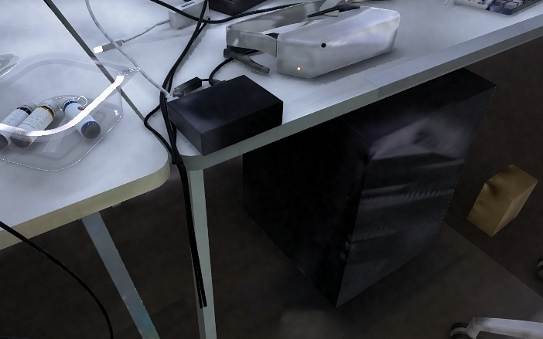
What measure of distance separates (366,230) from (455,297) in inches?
16.21

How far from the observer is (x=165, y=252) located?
1385 millimetres

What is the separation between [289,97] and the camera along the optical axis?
70.5 centimetres

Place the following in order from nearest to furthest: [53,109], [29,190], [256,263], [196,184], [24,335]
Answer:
[29,190]
[53,109]
[196,184]
[24,335]
[256,263]

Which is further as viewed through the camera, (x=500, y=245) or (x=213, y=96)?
(x=500, y=245)

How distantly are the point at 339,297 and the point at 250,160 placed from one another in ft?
1.473

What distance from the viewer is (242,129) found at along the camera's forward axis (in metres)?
0.606

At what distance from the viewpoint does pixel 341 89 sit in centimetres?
72.8

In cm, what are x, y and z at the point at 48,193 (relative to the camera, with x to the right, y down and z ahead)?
(-25.1, 2.7, 53.6)

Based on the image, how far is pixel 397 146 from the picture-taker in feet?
3.139

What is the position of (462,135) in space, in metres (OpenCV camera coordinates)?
(0.450, -0.080, 1.115)

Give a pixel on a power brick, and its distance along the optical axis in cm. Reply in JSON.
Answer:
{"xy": [213, 118], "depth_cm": 59.3}

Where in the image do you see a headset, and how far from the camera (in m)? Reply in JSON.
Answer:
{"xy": [378, 34], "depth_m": 0.779}

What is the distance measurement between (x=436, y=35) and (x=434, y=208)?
0.541m

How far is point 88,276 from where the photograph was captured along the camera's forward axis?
1.312 metres

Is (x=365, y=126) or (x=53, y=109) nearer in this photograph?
(x=53, y=109)

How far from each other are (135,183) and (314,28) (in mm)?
374

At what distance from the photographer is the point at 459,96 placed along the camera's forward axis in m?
1.025

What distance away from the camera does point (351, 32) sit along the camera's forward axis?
0.741 meters
